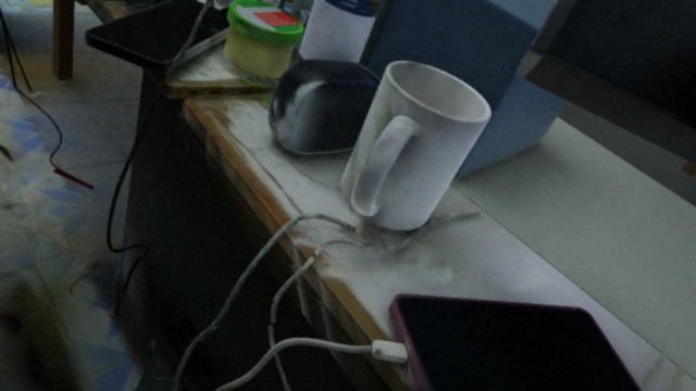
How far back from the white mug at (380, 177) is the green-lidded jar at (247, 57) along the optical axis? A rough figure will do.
About 6 inches
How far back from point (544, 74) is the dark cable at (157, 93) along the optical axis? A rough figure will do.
About 8 inches
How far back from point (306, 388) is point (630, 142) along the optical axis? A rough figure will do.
About 15 inches
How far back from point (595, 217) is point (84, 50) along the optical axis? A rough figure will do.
About 49 inches
